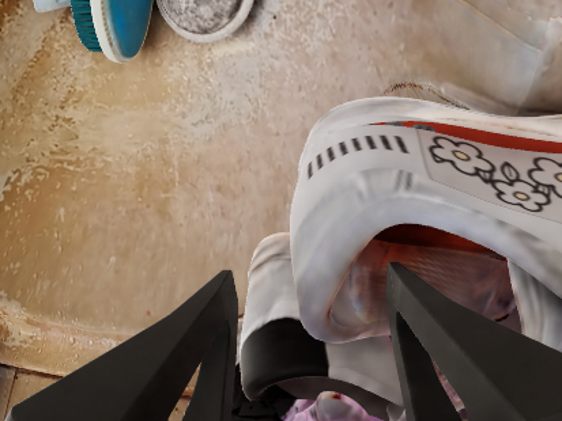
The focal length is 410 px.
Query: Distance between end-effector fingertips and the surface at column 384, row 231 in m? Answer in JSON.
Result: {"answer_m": 0.051}
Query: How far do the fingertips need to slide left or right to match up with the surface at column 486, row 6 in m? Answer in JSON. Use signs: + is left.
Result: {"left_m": -0.064}
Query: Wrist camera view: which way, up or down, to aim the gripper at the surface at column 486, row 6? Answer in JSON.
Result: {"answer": "up"}
